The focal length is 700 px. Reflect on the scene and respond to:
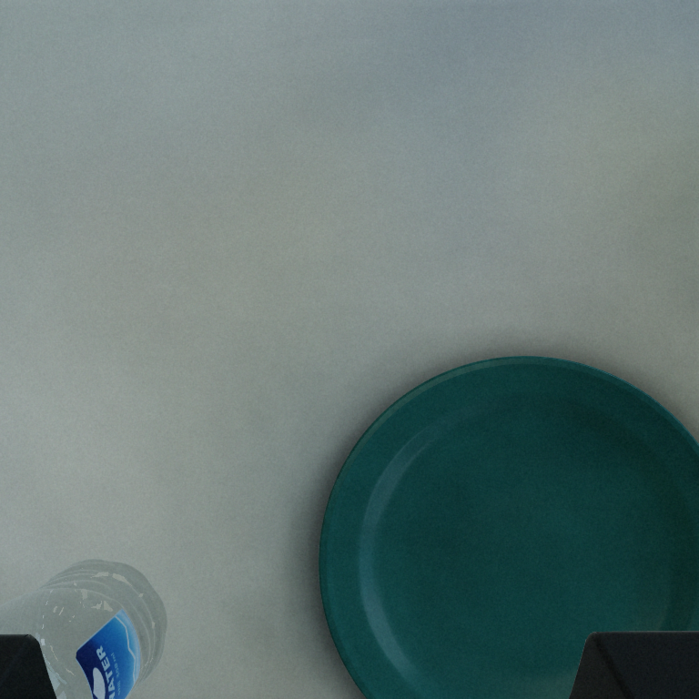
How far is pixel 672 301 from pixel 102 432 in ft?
0.842

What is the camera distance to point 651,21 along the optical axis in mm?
311

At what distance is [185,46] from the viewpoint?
0.319 m

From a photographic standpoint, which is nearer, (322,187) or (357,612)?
(357,612)

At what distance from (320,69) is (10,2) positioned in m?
0.147

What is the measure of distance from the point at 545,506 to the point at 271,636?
131mm

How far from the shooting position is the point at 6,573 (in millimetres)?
312

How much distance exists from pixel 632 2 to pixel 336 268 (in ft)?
0.577

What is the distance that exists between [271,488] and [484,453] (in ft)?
0.308

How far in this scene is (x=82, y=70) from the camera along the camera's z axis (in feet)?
1.052

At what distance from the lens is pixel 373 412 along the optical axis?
0.309 meters

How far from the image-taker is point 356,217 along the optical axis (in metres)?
0.313

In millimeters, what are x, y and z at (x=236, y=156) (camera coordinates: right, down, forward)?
(-51, -87, 316)

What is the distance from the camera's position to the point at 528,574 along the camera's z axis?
29.9 centimetres

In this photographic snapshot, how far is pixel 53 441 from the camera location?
1.030 ft

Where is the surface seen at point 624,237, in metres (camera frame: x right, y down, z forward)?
(0.120, -0.049, 0.307)

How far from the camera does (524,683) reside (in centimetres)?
29.6

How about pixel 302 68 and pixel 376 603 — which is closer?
pixel 376 603

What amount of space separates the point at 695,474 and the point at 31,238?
304 millimetres

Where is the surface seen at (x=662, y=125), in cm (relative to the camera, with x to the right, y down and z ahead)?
(13.7, -9.8, 30.9)

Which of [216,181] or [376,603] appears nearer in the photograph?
[376,603]
